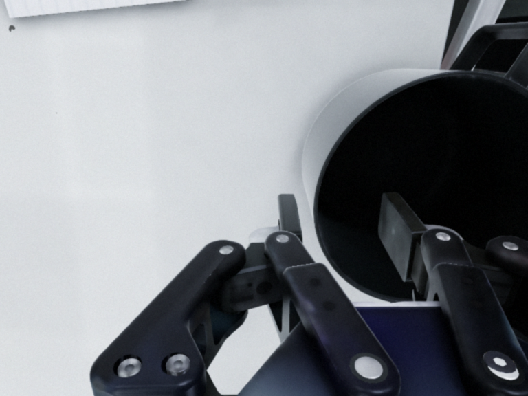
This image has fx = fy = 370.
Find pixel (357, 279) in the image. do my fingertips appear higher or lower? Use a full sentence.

In the image, the fingertips appear higher than pixel (357, 279).

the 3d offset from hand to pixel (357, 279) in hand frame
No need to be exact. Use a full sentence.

Getting the fingertips onto pixel (357, 279) requires moving 1 in to the right, 2 in down and 1 in forward.

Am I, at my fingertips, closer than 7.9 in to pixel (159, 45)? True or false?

True

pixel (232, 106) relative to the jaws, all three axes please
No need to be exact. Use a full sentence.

Measured from the fingertips in the gripper frame, pixel (232, 106) lies 2 in to the left, 1 in up and 4 in forward.

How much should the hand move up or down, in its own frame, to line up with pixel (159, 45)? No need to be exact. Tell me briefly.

Go 3 in up.

